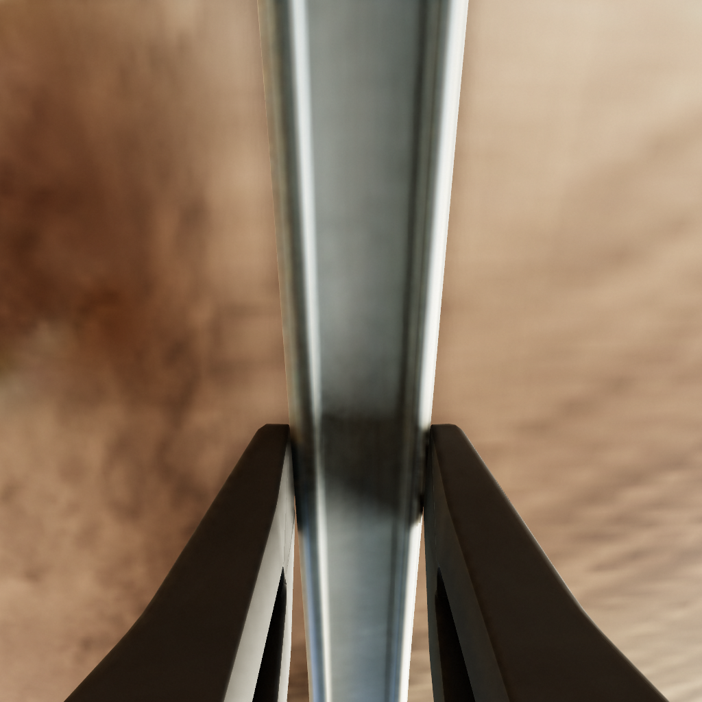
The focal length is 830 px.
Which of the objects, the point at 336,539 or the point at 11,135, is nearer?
the point at 11,135

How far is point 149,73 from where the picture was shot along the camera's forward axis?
7.4 cm

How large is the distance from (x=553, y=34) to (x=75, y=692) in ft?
0.219

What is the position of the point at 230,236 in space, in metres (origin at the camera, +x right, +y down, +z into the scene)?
(-0.013, -0.012, 0.086)

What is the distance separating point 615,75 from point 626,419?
5.1 cm

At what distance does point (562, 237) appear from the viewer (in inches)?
3.61

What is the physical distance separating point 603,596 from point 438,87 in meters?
0.109

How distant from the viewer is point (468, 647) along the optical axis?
66 millimetres

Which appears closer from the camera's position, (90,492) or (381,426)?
(381,426)

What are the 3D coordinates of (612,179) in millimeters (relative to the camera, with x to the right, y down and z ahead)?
(28, -18, 88)

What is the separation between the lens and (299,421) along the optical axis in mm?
83

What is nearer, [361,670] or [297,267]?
[297,267]

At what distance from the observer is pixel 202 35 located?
2.85 inches

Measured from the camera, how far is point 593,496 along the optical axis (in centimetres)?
12.4

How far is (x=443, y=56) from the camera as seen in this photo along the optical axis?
0.060 meters

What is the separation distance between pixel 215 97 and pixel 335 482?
4.2cm

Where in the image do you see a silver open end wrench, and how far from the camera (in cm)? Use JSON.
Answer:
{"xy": [365, 135], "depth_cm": 6.4}

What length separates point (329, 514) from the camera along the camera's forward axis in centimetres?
9.5
